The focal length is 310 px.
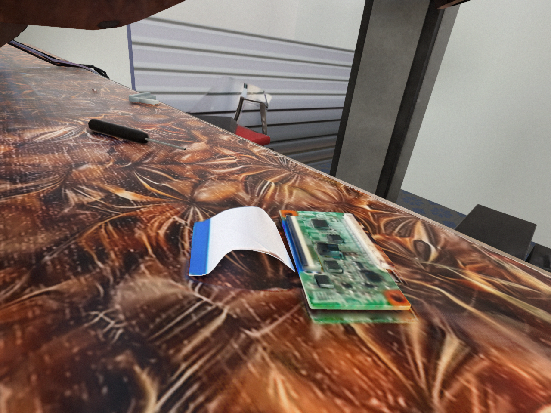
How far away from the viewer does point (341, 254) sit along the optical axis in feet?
0.37

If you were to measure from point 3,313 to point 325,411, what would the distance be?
8.2 cm

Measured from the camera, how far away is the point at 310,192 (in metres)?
0.17

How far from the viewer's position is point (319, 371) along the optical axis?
0.07 metres

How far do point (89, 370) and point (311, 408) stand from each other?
0.05 meters

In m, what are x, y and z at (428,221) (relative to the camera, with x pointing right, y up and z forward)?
(0.076, -0.008, 0.155)

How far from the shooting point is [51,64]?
0.54 meters

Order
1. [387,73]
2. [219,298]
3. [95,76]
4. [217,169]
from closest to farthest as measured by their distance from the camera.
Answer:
[219,298] → [217,169] → [95,76] → [387,73]

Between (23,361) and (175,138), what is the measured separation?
0.603ft

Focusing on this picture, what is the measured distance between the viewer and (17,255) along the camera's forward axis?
0.321ft

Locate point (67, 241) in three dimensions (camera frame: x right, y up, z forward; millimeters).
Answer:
(-72, -12, 107)

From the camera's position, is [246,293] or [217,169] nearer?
[246,293]

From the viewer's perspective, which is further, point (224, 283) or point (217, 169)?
point (217, 169)

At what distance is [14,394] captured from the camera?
62 millimetres

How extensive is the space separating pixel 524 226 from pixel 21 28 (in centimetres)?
130.3

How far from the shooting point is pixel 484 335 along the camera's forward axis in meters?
0.09

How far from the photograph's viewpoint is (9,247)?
0.10m
